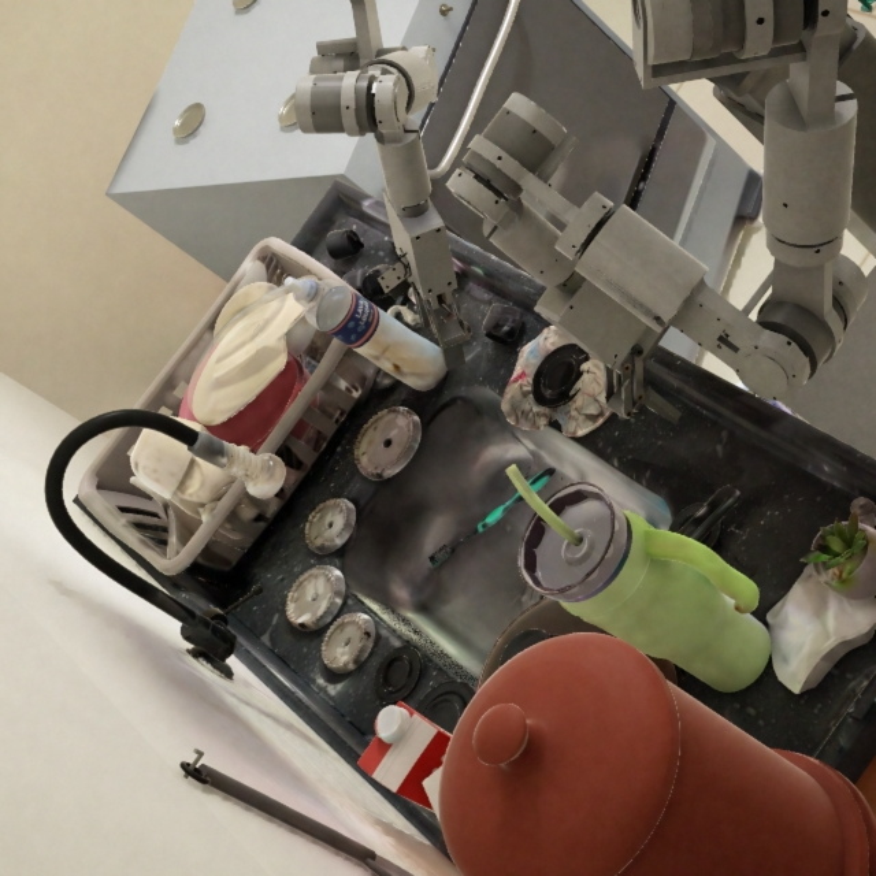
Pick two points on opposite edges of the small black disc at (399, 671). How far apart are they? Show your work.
True span ≈ 6.8 cm
Edges: (384, 703), (411, 647)
Span in pixels = √((411 − 384)² + (703 − 647)²) = 62 px
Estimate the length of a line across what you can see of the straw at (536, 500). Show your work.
True span ≈ 9.7 cm
Edges: (506, 468), (579, 545)
Span in pixels = √((579 − 506)² + (545 − 468)²) = 106 px
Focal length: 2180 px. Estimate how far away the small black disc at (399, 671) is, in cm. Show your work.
Distance from the camera = focal length × true span / span in pixels = 2180 × 6.8 / 62 = 239.1 cm
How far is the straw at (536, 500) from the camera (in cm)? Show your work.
Distance from the camera = focal length × true span / span in pixels = 2180 × 9.7 / 106 = 199.5 cm
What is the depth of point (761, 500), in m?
2.167
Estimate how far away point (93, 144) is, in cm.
389.6
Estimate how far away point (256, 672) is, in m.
2.439
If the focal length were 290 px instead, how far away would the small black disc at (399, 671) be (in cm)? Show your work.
Distance from the camera = focal length × true span / span in pixels = 290 × 6.8 / 62 = 31.8 cm
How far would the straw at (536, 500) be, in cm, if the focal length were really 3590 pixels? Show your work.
Distance from the camera = focal length × true span / span in pixels = 3590 × 9.7 / 106 = 328.5 cm
